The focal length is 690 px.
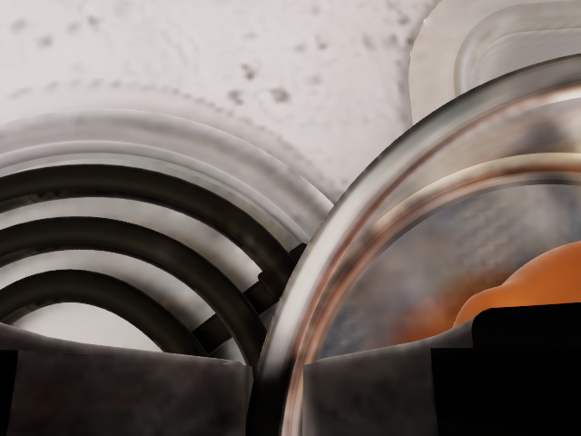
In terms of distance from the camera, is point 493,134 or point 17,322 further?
point 17,322

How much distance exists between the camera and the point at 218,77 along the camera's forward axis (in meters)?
0.15

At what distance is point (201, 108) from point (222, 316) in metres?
0.05

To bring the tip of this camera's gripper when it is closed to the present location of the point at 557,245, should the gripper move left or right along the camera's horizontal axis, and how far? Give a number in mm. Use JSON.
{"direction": "right", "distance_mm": 43}

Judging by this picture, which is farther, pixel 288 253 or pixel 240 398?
pixel 288 253

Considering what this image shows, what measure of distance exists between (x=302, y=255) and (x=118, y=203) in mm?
78

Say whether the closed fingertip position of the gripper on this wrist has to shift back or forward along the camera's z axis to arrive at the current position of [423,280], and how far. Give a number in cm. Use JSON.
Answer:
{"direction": "forward", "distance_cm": 1.9}

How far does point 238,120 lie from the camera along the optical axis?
0.15 m

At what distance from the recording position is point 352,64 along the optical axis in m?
0.15

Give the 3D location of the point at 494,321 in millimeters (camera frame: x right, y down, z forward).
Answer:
(6, 3, 19)

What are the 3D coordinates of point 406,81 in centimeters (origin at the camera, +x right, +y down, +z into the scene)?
(2.6, -3.1, 15.4)

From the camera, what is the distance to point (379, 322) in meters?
0.10

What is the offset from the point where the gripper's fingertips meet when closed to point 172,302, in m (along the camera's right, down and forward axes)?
(-0.021, -0.005, 0.054)

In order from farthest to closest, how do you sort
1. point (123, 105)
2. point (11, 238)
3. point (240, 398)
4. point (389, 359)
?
point (123, 105), point (11, 238), point (240, 398), point (389, 359)

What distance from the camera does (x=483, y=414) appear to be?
0.130 feet

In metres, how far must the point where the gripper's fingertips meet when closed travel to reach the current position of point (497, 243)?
0.04

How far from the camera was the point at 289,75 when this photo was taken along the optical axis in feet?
0.51

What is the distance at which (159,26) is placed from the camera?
0.16 meters

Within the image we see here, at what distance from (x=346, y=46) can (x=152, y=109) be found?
46mm

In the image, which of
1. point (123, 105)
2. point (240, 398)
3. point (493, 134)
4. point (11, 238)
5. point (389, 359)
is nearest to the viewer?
point (389, 359)

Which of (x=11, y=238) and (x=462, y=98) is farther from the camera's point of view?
(x=11, y=238)

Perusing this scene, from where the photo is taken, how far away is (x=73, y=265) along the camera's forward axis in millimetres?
138

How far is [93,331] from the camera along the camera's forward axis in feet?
0.44

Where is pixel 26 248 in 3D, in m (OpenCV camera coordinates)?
(-0.049, 0.006, 0.128)

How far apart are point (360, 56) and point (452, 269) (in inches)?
2.72

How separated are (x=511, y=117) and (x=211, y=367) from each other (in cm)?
5.3

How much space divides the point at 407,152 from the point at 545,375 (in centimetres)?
4.4
